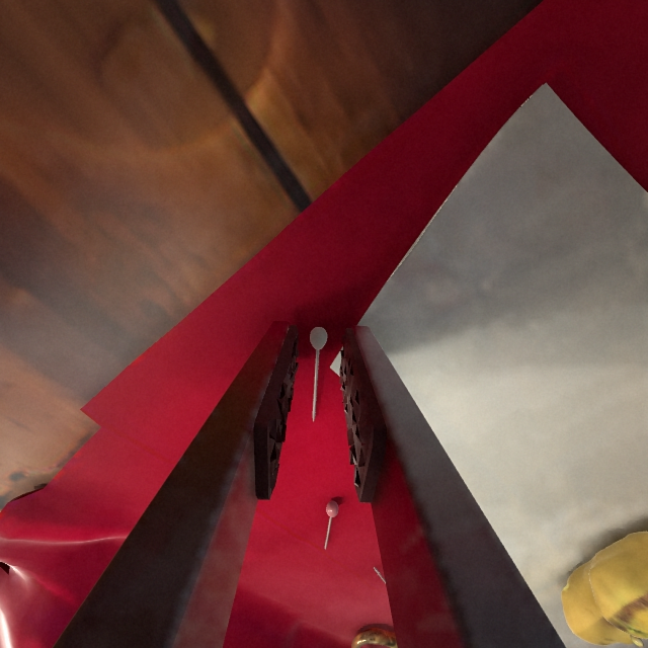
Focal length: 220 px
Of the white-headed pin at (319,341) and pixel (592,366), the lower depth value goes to the white-headed pin at (319,341).
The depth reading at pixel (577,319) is 0.085 m.
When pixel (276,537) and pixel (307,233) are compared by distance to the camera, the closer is pixel (307,233).
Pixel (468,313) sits 0.078 m from the camera.
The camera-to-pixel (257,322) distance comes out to 0.073 m.
